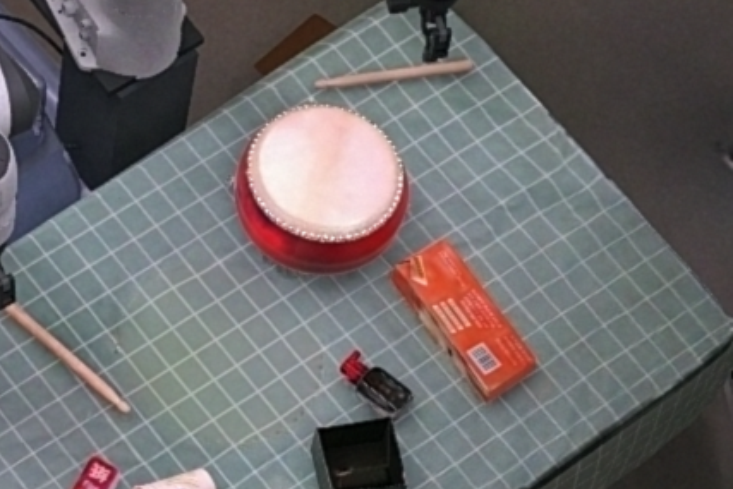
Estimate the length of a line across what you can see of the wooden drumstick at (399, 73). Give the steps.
Physical span ≈ 23.6 cm
Endpoints: (314, 85), (471, 64)
Span in pixels = √((471 − 314)² + (85 − 64)²) = 158 px
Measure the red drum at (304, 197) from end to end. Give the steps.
Physical span ≈ 24.0 cm
Endpoints: (243, 228), (397, 151)
Span in pixels = √((397 − 243)² + (228 − 151)²) = 172 px
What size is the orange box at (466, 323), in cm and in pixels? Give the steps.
Physical span ≈ 23.1 cm
Endpoints: (415, 255), (513, 384)
Span in pixels = √((513 − 415)² + (384 − 255)²) = 162 px
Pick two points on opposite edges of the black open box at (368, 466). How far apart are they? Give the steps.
Physical span ≈ 11.8 cm
Endpoints: (316, 475), (401, 461)
Span in pixels = √((401 − 316)² + (475 − 461)²) = 86 px
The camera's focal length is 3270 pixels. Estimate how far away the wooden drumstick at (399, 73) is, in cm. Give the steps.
Distance from the camera = focal length × physical span / span in pixels = 3270 × 23.6 / 158 = 488.4 cm
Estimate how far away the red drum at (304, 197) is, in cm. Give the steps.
Distance from the camera = focal length × physical span / span in pixels = 3270 × 24.0 / 172 = 456.3 cm
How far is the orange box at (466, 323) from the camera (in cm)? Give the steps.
Distance from the camera = focal length × physical span / span in pixels = 3270 × 23.1 / 162 = 466.3 cm
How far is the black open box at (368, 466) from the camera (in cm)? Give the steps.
Distance from the camera = focal length × physical span / span in pixels = 3270 × 11.8 / 86 = 448.7 cm
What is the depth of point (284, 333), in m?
4.56
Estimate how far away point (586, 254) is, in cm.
466.1
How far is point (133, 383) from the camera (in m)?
4.50
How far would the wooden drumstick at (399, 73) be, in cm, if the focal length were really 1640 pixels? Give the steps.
Distance from the camera = focal length × physical span / span in pixels = 1640 × 23.6 / 158 = 245.0 cm
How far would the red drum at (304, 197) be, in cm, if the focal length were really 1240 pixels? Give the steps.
Distance from the camera = focal length × physical span / span in pixels = 1240 × 24.0 / 172 = 173.0 cm
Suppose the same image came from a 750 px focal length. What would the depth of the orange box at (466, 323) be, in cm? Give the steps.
Distance from the camera = focal length × physical span / span in pixels = 750 × 23.1 / 162 = 106.9 cm
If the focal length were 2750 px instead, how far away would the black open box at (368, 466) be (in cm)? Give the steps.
Distance from the camera = focal length × physical span / span in pixels = 2750 × 11.8 / 86 = 377.3 cm
